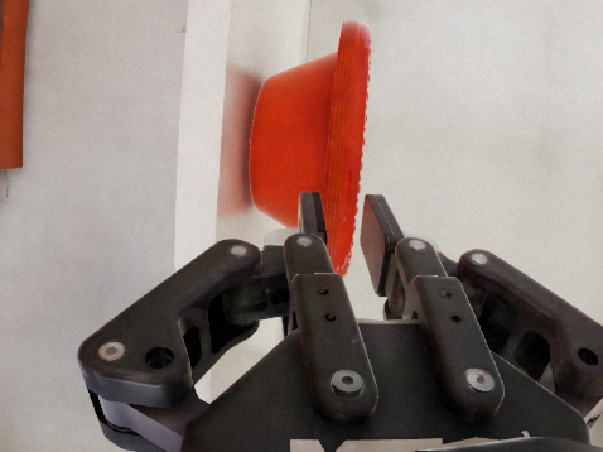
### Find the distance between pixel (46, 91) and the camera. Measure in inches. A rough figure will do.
20 in

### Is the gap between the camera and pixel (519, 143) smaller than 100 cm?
yes

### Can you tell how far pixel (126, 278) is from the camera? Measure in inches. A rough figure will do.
21 in

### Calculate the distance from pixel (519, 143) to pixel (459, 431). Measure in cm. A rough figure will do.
44 cm

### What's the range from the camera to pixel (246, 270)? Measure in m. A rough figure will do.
0.12 m

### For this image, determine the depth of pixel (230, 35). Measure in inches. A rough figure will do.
7 in

